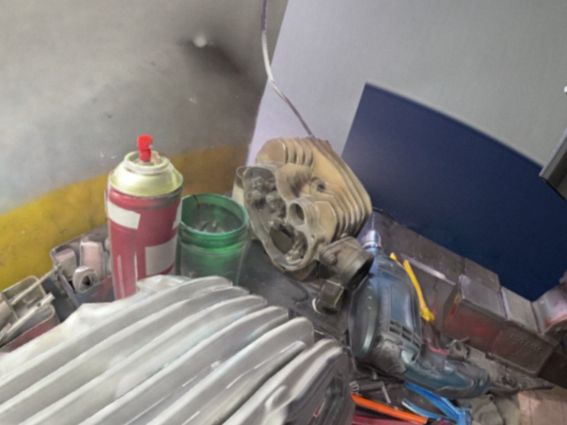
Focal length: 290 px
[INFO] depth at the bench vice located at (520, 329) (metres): 0.260
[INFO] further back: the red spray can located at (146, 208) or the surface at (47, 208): surface at (47, 208)
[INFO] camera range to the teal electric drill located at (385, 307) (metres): 0.284
